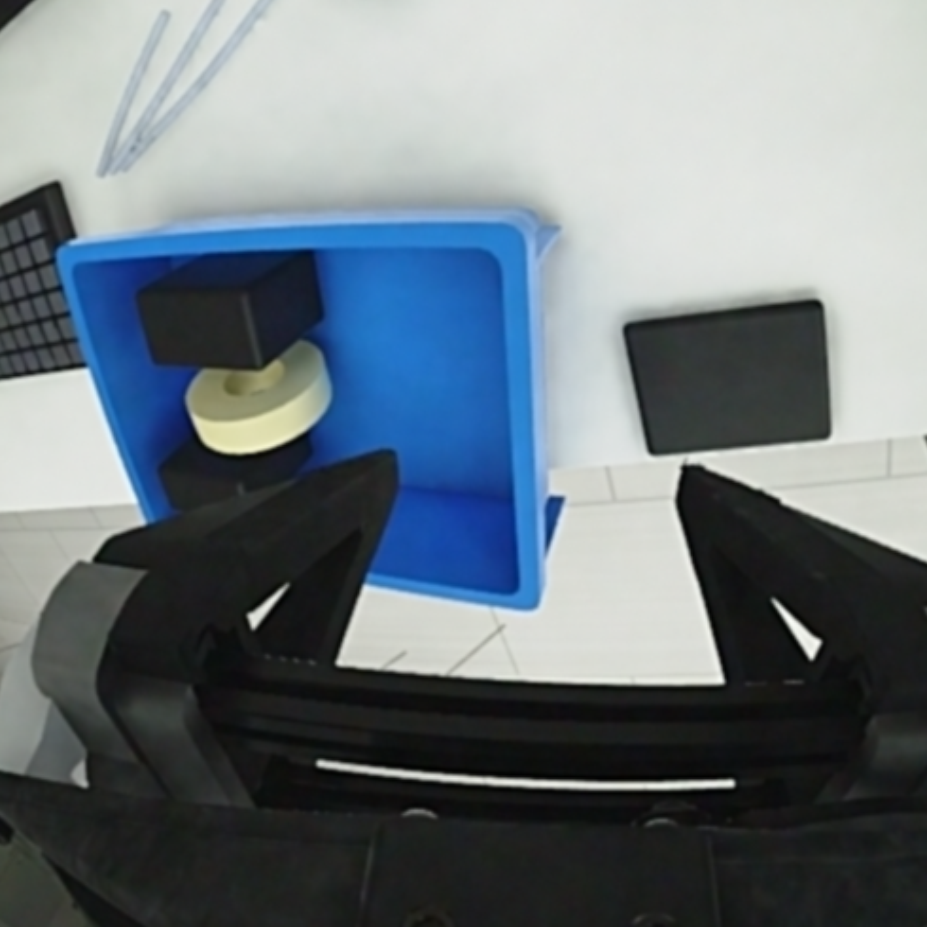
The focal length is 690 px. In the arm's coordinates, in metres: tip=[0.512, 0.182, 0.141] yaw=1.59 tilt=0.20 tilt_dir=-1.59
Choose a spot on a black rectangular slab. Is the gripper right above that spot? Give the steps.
Black rectangular slab: at (710, 379)
Going straight down, the gripper lands at: (619, 262)
Error right in the image ≈ 0.046 m
Error up in the image ≈ -0.045 m
Image right, in the arm's axes = (cos(yaw), sin(yaw)) = (cos(1.59), sin(1.59)) = (-0.019, 1.000)
Image up, in the arm's axes = (-sin(yaw), cos(yaw)) = (-1.000, -0.019)
Move = error right × image right + error up × image up = 0.046 × (-0.019, 1.000) + (-0.045) × (-1.000, -0.019) = (0.044, 0.047) m
Goal = tip + move = (0.512, 0.182) + (0.044, 0.047) = (0.556, 0.229) m
Distance to move = √(0.044² + 0.047²) = 0.064 m
Lined up (within 0.02 m)? 0.064 ≥ 0.02, so no
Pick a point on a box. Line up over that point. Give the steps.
Box: at (184, 309)
Going straight down, the gripper lands at: (619, 262)
Error right in the image ≈ -0.181 m
Error up in the image ≈ -0.015 m
Image right, in the arm's axes = (cos(yaw), sin(yaw)) = (cos(1.59), sin(1.59)) = (-0.019, 1.000)
Image up, in the arm's axes = (-sin(yaw), cos(yaw)) = (-1.000, -0.019)
Move = error right × image right + error up × image up = -0.181 × (-0.019, 1.000) + (-0.015) × (-1.000, -0.019) = (0.018, -0.181) m
Goal = tip + move = (0.512, 0.182) + (0.018, -0.181) = (0.530, 0.001) m
Distance to move = √(0.018² + (-0.181)²) = 0.182 m
Lined up to begin with (within 0.02 m)? 0.182 ≥ 0.02, so no
